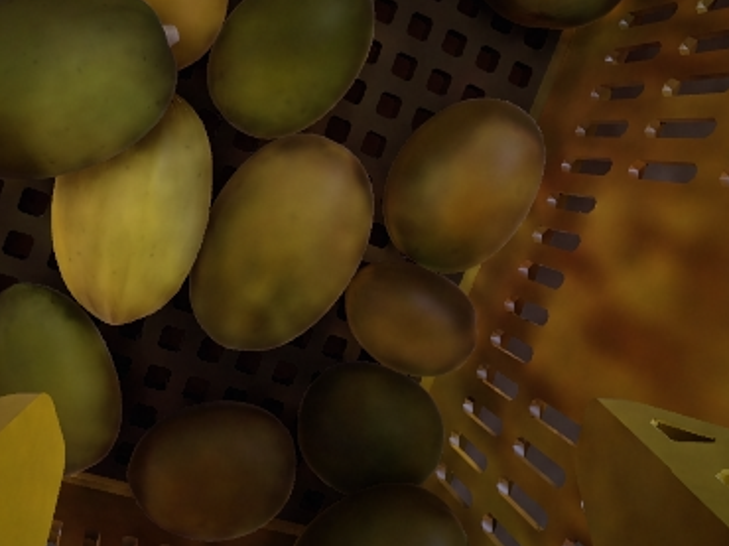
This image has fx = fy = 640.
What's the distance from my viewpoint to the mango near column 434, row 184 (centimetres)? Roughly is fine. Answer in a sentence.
The distance between the lens and the mango near column 434, row 184 is 27cm.

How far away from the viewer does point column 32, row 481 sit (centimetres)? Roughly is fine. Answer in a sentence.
Point column 32, row 481 is at a depth of 8cm.

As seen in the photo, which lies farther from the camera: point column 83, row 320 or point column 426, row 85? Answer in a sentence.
Of the pair point column 83, row 320 and point column 426, row 85, the one farther out is point column 426, row 85.

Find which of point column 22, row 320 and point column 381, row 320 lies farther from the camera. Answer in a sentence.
Comparing point column 381, row 320 and point column 22, row 320, the more distant object is point column 381, row 320.

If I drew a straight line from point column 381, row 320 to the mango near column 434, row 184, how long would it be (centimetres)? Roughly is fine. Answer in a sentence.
In the real scene, point column 381, row 320 and the mango near column 434, row 184 are separated by 6cm, point to point.

